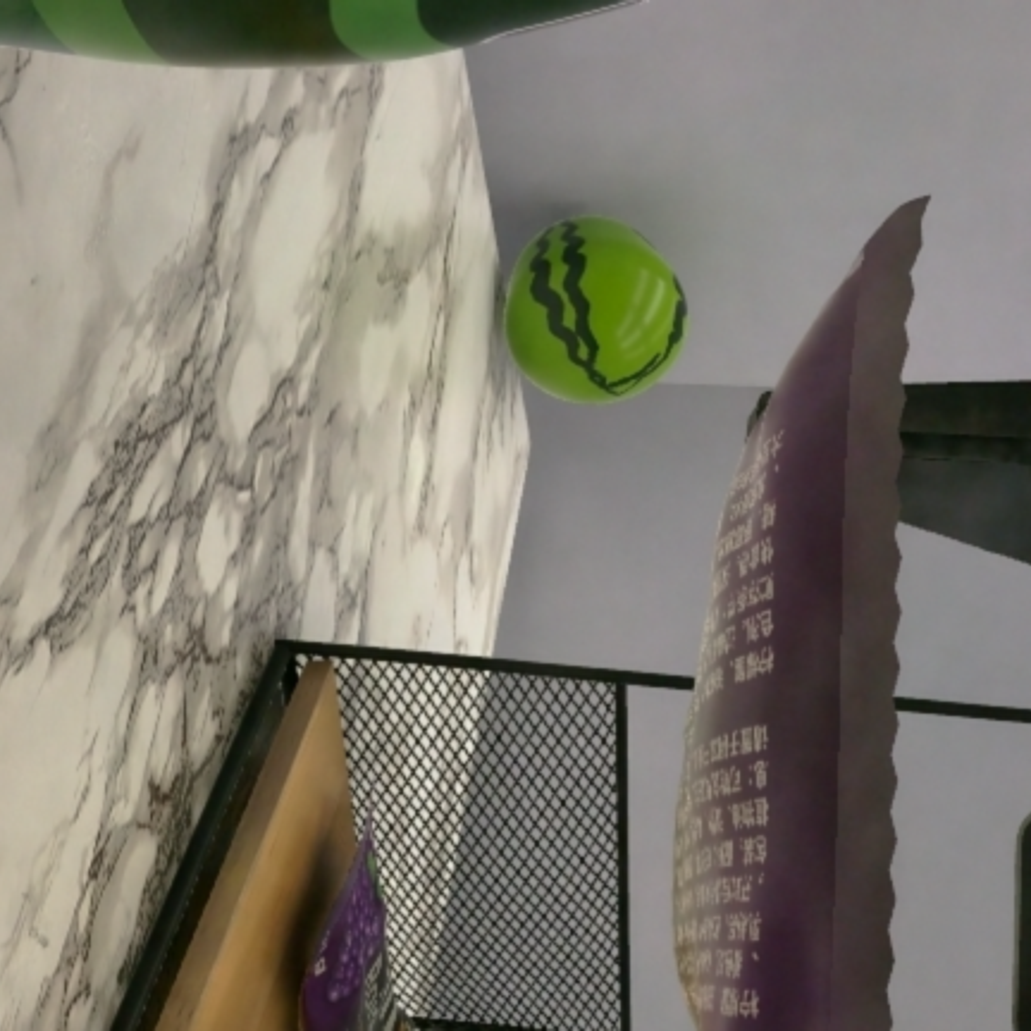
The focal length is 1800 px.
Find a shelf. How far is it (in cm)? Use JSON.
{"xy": [304, 829], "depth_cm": 47.9}
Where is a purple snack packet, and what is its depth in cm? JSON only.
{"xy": [810, 721], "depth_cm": 12.1}
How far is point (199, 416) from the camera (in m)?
0.431
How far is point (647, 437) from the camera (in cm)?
90.2
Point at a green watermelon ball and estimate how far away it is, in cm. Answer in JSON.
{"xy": [585, 330], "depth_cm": 76.1}
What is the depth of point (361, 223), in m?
0.562
